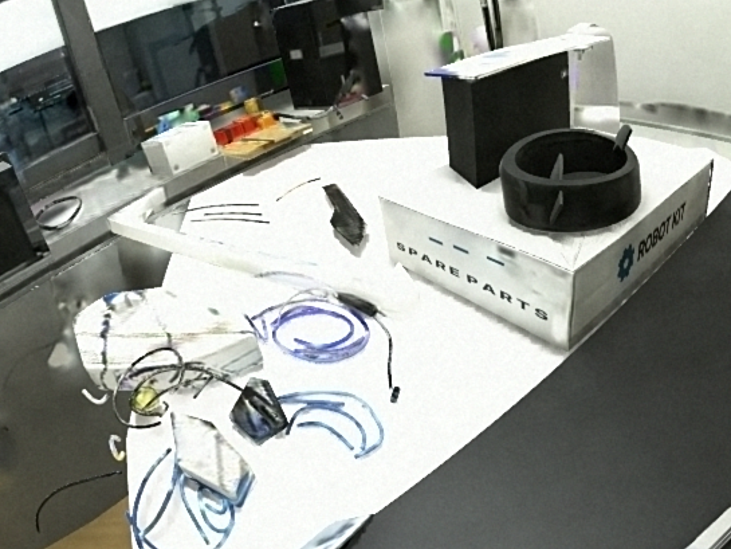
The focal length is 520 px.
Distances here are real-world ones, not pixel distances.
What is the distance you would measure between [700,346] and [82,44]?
1.69 meters

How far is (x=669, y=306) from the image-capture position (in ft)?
1.80

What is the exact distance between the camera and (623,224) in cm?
55.5

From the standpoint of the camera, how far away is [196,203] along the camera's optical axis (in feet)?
3.87

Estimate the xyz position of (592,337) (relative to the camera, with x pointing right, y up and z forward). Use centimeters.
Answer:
(24.8, -6.7, 53.3)

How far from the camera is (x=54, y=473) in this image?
3.766 feet

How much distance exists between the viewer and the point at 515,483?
1.317 ft

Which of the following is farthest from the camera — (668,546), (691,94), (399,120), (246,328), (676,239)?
(399,120)

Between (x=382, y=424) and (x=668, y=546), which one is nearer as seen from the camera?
(x=668, y=546)

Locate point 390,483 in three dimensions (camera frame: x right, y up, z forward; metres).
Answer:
(0.025, -0.190, 0.451)

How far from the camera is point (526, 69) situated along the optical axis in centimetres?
67.6

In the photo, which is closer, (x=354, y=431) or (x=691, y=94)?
(x=354, y=431)

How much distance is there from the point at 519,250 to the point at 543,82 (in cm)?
33.3

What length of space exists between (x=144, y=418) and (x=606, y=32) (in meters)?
1.11

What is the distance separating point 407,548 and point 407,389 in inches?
8.04

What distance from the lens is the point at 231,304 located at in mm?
767

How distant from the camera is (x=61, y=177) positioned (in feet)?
4.67
